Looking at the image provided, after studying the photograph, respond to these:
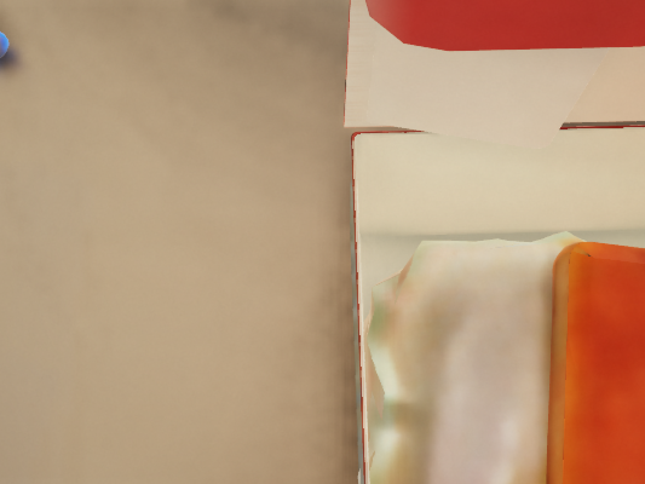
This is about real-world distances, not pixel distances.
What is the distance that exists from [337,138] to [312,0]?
46 mm

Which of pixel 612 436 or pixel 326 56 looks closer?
pixel 612 436

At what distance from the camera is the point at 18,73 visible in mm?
244

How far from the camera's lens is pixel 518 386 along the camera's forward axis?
0.561 ft

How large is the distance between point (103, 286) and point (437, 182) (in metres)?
0.087

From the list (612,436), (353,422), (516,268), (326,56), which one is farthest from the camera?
(326,56)

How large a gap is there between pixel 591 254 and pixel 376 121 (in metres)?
0.050

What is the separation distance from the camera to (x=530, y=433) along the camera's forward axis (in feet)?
0.550

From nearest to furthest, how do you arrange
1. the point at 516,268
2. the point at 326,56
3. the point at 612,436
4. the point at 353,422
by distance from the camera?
the point at 612,436 → the point at 516,268 → the point at 353,422 → the point at 326,56

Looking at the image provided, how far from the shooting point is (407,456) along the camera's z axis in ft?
0.553

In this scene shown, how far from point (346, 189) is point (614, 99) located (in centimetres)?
8.0

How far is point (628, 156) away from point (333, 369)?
0.083m

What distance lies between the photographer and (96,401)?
0.684ft

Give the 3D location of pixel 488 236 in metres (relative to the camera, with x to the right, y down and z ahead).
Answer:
(0.042, -0.001, 0.223)

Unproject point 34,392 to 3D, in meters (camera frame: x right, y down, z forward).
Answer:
(-0.069, 0.036, 0.209)

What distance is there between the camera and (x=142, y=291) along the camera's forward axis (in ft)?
0.719

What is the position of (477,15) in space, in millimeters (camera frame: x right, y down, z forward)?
(19, -28, 110)

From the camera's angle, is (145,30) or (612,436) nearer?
(612,436)

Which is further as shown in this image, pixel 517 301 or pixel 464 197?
pixel 464 197

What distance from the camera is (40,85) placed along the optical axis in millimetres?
243

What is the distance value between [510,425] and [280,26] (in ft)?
0.444

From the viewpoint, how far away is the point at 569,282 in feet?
0.569

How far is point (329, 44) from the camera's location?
0.811ft
